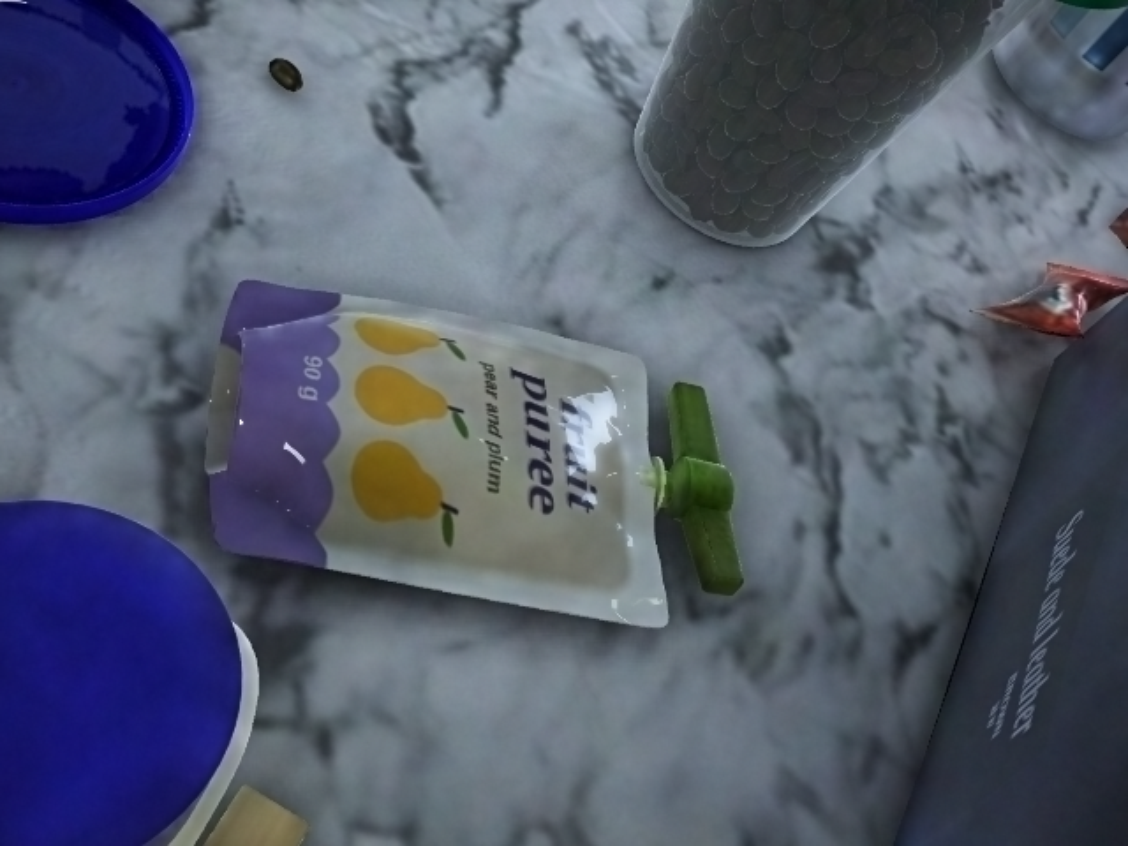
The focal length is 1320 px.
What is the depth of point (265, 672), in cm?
27.9
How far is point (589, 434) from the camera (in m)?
0.326
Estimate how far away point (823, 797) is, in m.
0.317
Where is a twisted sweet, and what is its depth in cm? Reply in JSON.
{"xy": [1053, 316], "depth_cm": 42.7}
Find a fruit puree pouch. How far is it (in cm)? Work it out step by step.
Location: (360, 395)
Endpoints: (210, 408), (672, 493)
Span in pixels = sqrt((672 - 210)^2 + (493 - 408)^2) = 470 px
Real span ≈ 11.4 cm
Depth = focal length * real span / span in pixels = 1320 * 11.4 / 470 = 32.0 cm
